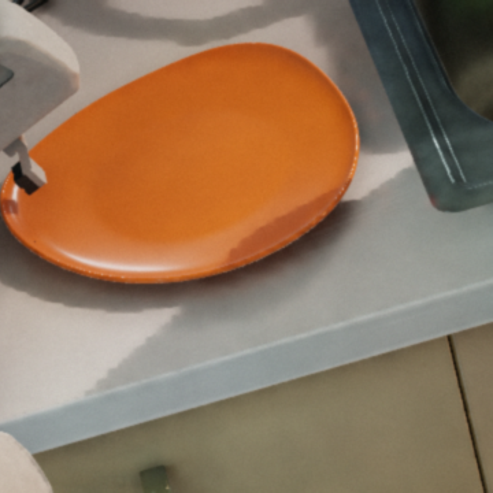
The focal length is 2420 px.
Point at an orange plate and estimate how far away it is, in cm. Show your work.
Pixel: (171, 137)
Opposite edges: (32, 251), (343, 96)
Size in the image = √((343 − 32)² + (251 − 96)²) = 347 px
Real size ≈ 23.6 cm
Distance from the camera = focal length × real size / size in the image = 2420 × 23.6 / 347 = 164.6 cm
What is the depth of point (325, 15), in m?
1.728
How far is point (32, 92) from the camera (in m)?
1.549
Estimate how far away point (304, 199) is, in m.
1.555
